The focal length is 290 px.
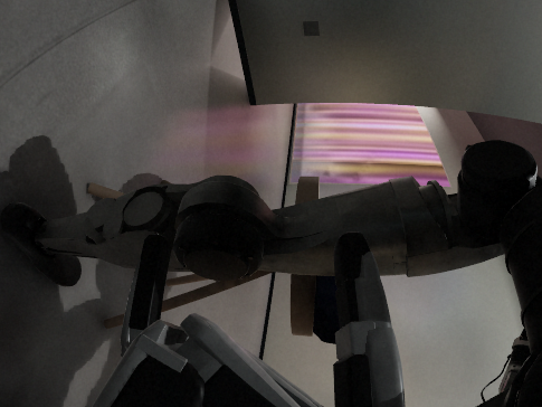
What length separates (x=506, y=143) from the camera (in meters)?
0.245

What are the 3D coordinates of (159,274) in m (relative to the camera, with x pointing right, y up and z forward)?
(-0.049, -0.031, 0.119)

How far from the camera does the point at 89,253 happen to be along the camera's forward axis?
1.104 feet

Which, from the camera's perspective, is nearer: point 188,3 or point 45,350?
point 45,350

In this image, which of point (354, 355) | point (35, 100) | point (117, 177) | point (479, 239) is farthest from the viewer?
point (117, 177)

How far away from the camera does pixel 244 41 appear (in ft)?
5.061

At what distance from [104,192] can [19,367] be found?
0.380 meters

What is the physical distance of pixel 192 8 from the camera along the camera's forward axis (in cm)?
95.2

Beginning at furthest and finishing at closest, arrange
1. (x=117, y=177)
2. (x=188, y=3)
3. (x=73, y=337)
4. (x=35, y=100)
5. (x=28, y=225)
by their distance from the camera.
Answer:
1. (x=188, y=3)
2. (x=117, y=177)
3. (x=73, y=337)
4. (x=35, y=100)
5. (x=28, y=225)

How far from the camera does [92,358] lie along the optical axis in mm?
497

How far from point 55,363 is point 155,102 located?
28.37 inches

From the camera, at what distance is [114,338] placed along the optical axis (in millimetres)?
584

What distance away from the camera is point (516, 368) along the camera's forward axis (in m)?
0.339

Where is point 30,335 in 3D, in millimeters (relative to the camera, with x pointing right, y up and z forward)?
(-415, -227, 349)

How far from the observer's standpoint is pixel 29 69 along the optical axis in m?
0.345

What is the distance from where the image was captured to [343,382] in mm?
96

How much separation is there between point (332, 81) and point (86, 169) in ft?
5.058

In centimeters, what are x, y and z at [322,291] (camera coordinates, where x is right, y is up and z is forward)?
(7.9, -13.2, 42.5)

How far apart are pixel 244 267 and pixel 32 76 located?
1.594 feet

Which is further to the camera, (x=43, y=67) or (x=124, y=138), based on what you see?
(x=124, y=138)

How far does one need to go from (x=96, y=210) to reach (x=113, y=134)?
372 mm

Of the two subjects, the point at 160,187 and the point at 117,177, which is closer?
the point at 160,187

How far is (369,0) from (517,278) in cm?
161.5
